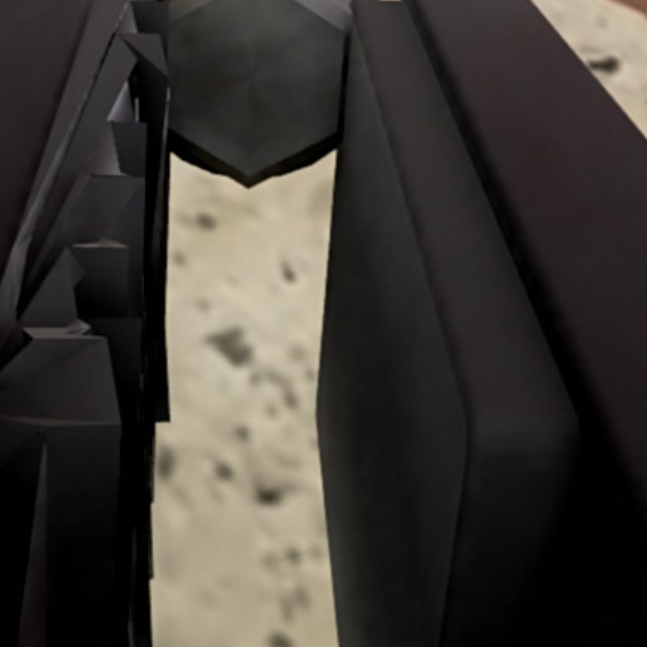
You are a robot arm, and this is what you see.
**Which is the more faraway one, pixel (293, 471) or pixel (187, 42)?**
Pixel (293, 471).

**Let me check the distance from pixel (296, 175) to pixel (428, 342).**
12.9 centimeters.

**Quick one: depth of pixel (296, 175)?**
17.2 centimeters.

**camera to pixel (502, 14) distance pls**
7.1 centimeters.

